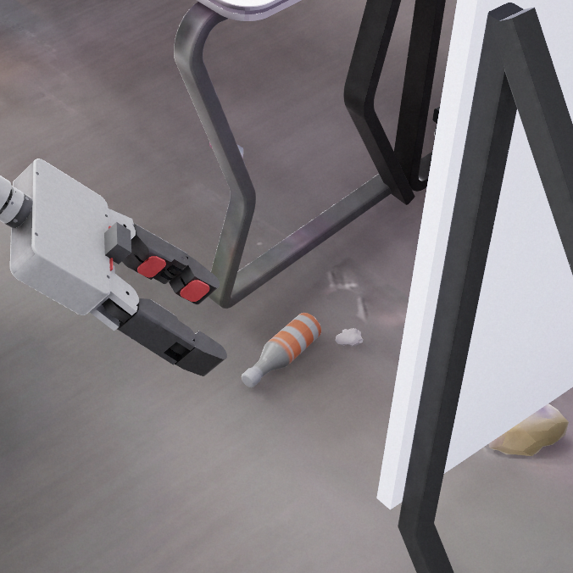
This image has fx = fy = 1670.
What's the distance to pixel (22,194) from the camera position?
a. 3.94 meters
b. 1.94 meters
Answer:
b
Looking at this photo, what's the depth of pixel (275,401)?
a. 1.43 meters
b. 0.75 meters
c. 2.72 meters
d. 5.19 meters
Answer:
c
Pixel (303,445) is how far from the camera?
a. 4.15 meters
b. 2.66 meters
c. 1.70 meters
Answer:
b
